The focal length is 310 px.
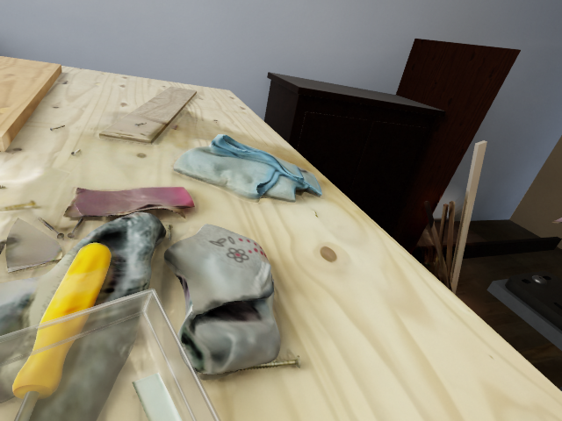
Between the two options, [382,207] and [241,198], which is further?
[382,207]

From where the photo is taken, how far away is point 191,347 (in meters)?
0.156

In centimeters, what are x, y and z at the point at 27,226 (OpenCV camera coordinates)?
(-20.0, 1.3, 24.8)

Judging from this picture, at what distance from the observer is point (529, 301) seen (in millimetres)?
288

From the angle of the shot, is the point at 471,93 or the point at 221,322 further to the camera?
the point at 471,93

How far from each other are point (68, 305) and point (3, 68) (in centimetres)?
70.1

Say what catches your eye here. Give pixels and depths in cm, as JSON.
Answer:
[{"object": "grey rag", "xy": [232, 337], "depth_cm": 16.5}, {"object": "blue cloth", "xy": [236, 165], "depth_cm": 38.7}, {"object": "plank", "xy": [158, 105], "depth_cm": 63.7}, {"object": "magenta sandpaper sheet", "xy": [77, 207], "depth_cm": 27.8}]

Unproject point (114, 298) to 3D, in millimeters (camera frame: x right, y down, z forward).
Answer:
(-101, 53, 189)

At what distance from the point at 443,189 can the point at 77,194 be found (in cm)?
150.1

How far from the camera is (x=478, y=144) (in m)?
1.142

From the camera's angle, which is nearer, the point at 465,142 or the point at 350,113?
the point at 350,113

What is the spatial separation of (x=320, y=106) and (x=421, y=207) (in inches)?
30.32

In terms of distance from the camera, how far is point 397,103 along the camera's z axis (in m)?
1.282

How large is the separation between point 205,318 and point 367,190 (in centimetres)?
139.0

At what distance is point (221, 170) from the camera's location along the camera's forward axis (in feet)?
1.235

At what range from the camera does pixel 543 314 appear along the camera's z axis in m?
0.278

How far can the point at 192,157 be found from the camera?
40.4 centimetres

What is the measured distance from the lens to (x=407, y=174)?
154.2 cm
